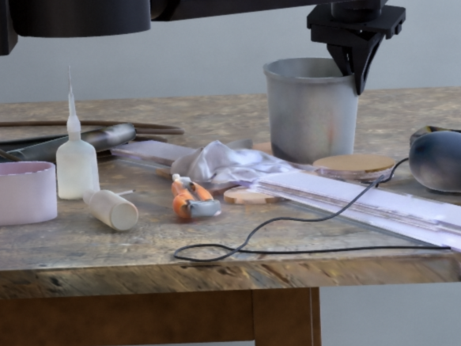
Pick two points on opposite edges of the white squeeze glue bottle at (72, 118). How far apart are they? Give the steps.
Physical size ≈ 15.0 cm
Opposite edges: (68, 65), (79, 199)
Size in the image = √((79 - 68)² + (199 - 65)²) = 134 px
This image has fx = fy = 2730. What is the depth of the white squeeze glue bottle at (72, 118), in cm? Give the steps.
Depth = focal length × physical size / size in the image = 2730 × 15.0 / 134 = 305.6 cm
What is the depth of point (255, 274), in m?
2.757
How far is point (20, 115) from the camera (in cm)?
358.4
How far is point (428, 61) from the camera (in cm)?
385.2
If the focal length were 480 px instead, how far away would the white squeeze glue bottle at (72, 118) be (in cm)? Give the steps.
Depth = focal length × physical size / size in the image = 480 × 15.0 / 134 = 53.7 cm
